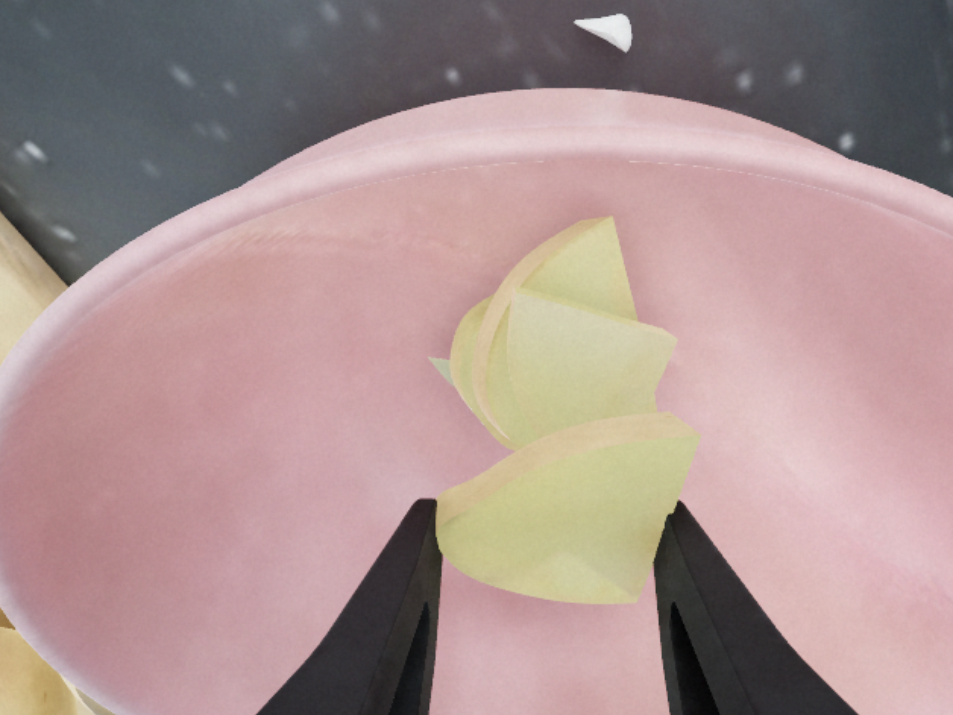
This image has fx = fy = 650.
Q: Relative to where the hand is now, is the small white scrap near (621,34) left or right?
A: right
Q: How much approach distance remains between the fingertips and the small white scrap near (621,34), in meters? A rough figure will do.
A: 0.05
